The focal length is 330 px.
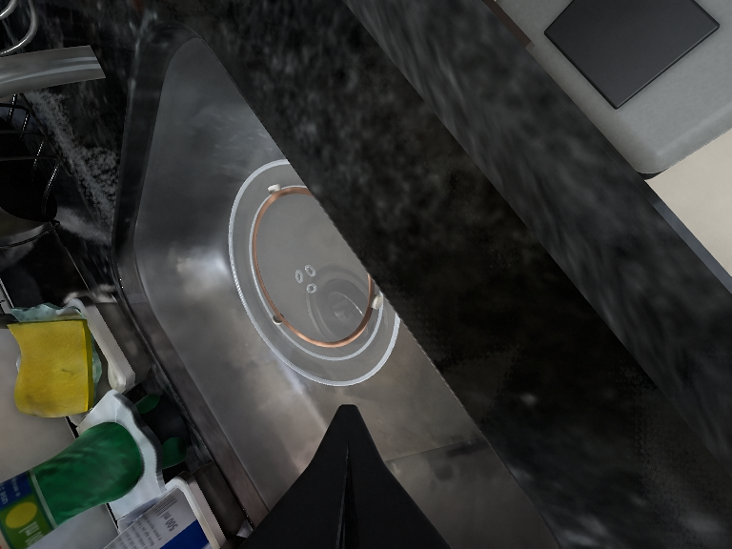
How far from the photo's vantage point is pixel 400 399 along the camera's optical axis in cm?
33.0

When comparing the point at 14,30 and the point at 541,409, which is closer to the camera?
the point at 541,409

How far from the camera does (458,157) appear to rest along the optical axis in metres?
0.11

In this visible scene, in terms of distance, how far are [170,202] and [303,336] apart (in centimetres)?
20.0

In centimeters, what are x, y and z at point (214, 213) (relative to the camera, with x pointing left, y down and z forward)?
(18.0, -7.2, 38.7)

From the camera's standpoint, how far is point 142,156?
0.920 ft

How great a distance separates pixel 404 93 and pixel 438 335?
0.09 m

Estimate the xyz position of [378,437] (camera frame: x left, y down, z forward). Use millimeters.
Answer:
(-14, 184, 366)

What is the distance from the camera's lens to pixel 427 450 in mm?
325

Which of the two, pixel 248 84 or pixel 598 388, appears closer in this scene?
pixel 598 388

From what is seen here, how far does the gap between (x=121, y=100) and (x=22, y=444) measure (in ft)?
1.31

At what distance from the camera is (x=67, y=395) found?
357 mm

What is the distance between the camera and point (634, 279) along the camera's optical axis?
0.08 m

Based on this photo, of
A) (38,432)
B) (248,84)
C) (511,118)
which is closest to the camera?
(511,118)

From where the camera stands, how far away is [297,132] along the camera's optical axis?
14.8cm

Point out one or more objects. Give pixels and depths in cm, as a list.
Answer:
- brown turntable roller ring (276, 318): 38.9 cm
- metal dish rack (55, 71): 19.1 cm
- green bottle (111, 457): 32.5 cm

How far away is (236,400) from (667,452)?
390 millimetres

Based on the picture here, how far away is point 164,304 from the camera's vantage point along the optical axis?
0.40 metres
